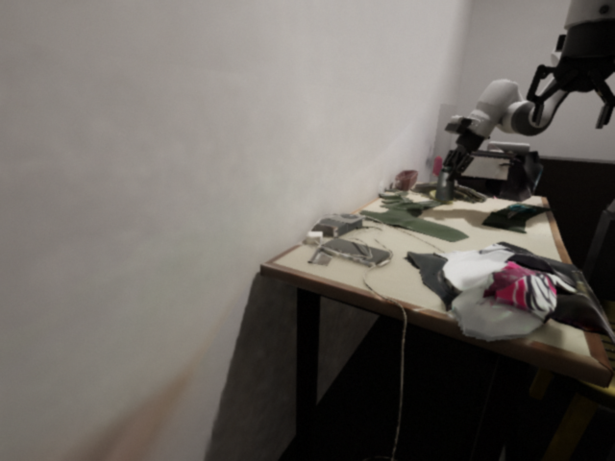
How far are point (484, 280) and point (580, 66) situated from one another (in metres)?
0.406

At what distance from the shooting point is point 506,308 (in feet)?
1.865

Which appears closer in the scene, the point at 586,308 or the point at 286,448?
the point at 586,308

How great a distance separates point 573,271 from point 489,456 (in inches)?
17.55

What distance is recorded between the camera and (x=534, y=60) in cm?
234.9

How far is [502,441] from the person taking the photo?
2.125 ft

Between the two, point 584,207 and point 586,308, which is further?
point 584,207

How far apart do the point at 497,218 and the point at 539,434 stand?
80.8cm

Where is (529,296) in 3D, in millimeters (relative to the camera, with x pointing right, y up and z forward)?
(403, -119, 590)

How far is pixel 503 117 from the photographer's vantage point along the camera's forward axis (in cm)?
103.1

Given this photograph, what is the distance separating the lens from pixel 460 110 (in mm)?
2683

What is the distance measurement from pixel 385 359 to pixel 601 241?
96.6 cm

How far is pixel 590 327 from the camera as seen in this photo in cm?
54.6

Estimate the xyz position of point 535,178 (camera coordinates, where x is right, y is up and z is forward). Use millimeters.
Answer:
(1011, 232, 1443)

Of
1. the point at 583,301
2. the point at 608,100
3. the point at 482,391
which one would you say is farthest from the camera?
the point at 482,391

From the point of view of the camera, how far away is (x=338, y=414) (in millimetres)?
1246

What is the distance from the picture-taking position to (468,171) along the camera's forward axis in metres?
1.477
